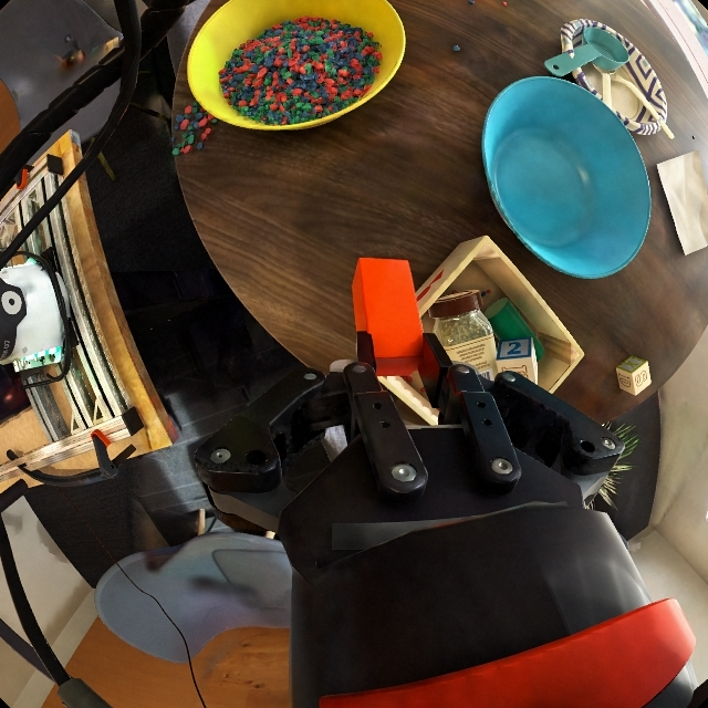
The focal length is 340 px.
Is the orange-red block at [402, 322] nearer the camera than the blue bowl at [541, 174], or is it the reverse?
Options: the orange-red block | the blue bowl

the orange-red block

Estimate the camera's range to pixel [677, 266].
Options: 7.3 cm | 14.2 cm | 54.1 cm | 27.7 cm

27.7 cm

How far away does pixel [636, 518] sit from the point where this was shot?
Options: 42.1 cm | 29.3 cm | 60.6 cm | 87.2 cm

87.2 cm

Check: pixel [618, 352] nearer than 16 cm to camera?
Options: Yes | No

No

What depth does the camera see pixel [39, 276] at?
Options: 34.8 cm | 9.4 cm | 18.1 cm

34.8 cm

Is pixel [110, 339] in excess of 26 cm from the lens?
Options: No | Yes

Yes

